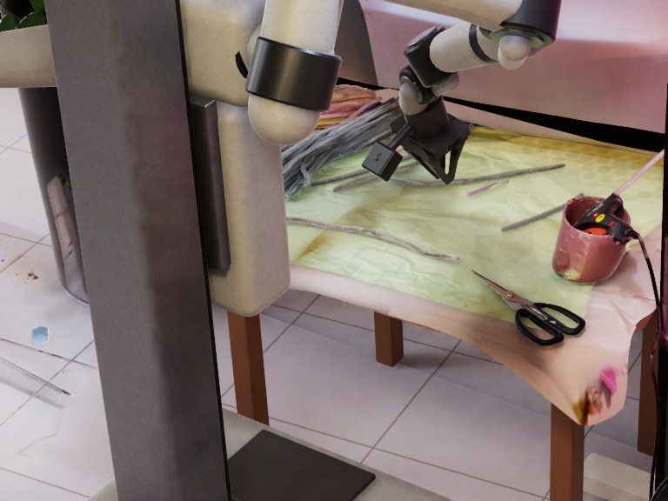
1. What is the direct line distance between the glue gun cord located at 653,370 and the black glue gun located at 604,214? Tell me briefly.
Just about 21 cm.
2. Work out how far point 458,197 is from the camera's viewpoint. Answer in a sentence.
Point 458,197 sits about 255 cm away.
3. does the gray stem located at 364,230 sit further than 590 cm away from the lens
no
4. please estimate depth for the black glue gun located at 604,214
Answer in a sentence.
It's 230 cm away.
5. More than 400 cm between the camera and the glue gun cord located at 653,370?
no
